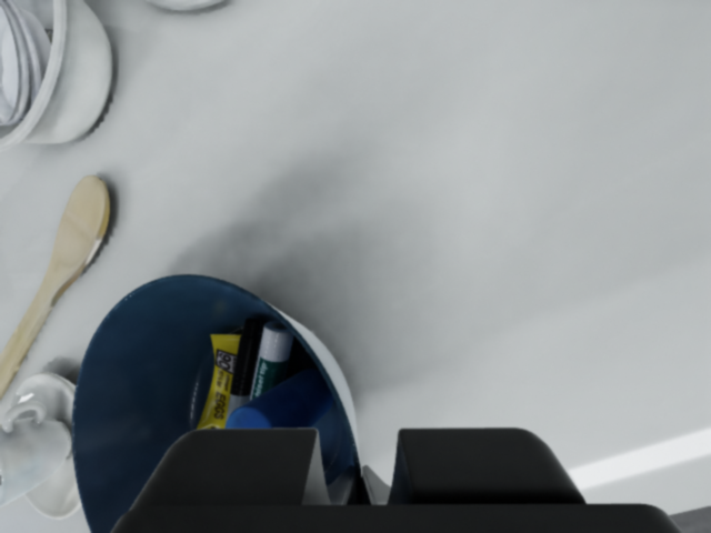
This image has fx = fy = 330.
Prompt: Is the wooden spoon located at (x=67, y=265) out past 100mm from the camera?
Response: yes

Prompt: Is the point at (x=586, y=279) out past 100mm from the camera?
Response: yes

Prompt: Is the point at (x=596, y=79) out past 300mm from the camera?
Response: no

